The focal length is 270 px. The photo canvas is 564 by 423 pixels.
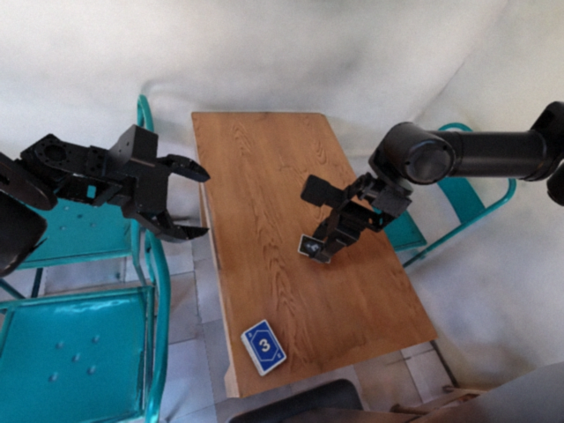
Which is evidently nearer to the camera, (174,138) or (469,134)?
(469,134)

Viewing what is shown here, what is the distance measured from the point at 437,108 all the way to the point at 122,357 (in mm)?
1439

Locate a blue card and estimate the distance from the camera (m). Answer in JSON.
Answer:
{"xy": [264, 345], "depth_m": 0.539}

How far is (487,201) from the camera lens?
1015 millimetres

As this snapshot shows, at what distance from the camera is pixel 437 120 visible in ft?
3.852

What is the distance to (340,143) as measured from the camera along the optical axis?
1.255m

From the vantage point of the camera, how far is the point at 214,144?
33.59 inches

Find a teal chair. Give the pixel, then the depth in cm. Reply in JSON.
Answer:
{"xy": [463, 208], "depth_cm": 102.8}

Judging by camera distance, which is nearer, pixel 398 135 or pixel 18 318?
pixel 398 135

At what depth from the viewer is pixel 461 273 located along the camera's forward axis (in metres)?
1.151

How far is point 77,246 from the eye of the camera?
0.865m

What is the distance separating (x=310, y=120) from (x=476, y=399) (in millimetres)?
920

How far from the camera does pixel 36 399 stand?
2.127 ft

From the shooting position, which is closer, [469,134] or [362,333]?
[469,134]

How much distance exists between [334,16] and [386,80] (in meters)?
0.347

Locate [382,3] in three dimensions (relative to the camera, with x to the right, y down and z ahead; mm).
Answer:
(288, -601, 787)

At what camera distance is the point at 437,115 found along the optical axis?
1.171 m

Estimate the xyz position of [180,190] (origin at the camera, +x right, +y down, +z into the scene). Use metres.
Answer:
(-0.464, -0.094, 1.246)

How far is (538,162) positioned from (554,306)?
0.744m
